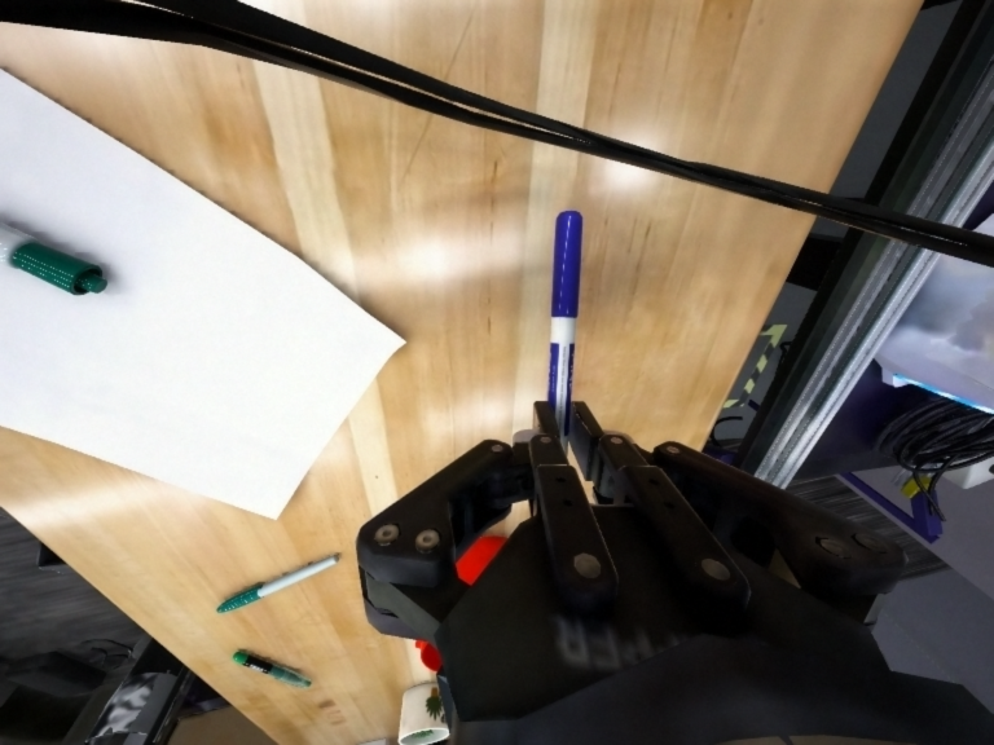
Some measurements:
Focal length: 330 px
The remaining forward travel before the fingers are even with the pale pen at column 297, row 576 is 9.8 centimetres.
In this image, the pale pen at column 297, row 576 sits on the gripper's left.
Measured in the wrist cam image, the pale pen at column 297, row 576's vertical distance from the end effector's aim line is 21.9 centimetres down.
